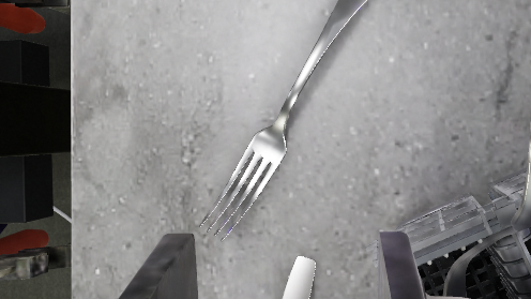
Query: State whether the utensil seen at (261,141) appears left or right of the gripper.
Result: Left.
Query: Report the distance the utensil seen at (261,141) lies ahead of the fingertips along the gripper's heading.
Result: 20.5 centimeters.
Query: find the forward offset of the spot at pixel (257,268) from the fingertips along the approach axis
Result: 19.0 centimeters.
Query: Please tell me how far I should go up or down in the gripper's own frame to center on the spot at pixel (257,268).
Result: 9.4 centimeters down.
Query: From the fingertips, how would one move along the gripper's axes to arrive at the spot at pixel (276,29)?
Result: 2.6 centimeters to the left, 4.9 centimeters up, 22.2 centimeters forward.
